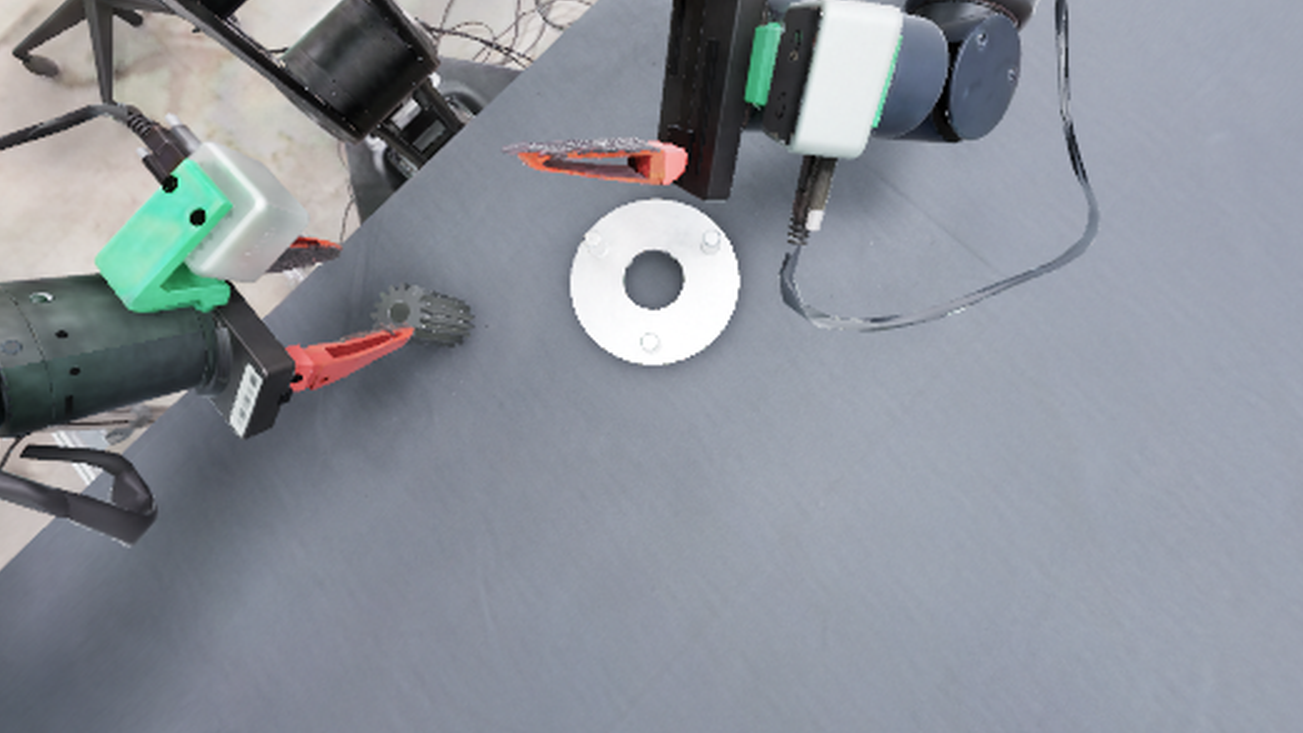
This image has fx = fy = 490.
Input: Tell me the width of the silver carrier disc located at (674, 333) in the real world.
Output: about 13.6 centimetres
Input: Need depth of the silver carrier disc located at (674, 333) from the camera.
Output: about 39.4 centimetres
